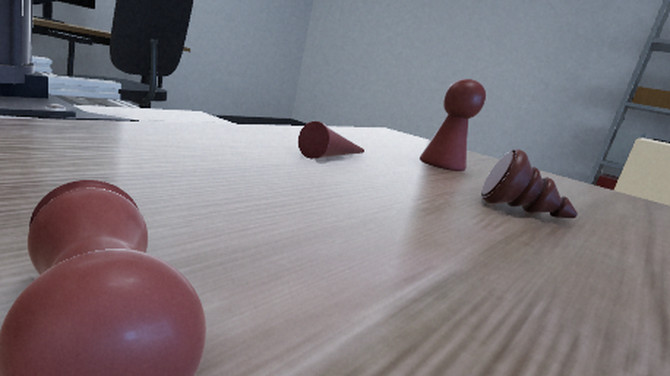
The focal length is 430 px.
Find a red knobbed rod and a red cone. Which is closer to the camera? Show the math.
Red knobbed rod: at (129, 360), depth ≈ 5.6 cm
Red cone: at (326, 141), depth ≈ 28.2 cm
Compare the depths: 5.6 < 28.2
Answer: red knobbed rod
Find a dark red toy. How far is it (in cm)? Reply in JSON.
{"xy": [533, 195], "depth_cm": 24.8}
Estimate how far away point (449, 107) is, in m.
0.344
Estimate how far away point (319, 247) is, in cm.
15.0
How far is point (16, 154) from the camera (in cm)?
18.4
